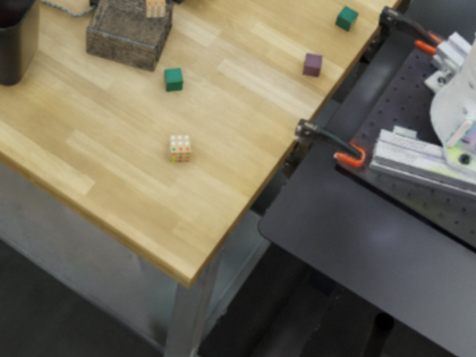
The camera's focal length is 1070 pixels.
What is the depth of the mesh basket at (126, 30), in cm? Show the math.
Real span ≈ 12.4 cm
Edges: (92, 16), (167, 38)
Apparent span = sqrt((167 - 92)^2 + (38 - 16)^2) = 78 px
Distance from the camera = focal length * real span / apparent span = 1070 * 12.4 / 78 = 170.1 cm
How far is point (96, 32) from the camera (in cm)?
162.2
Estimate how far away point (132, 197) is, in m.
1.53
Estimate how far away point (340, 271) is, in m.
1.48
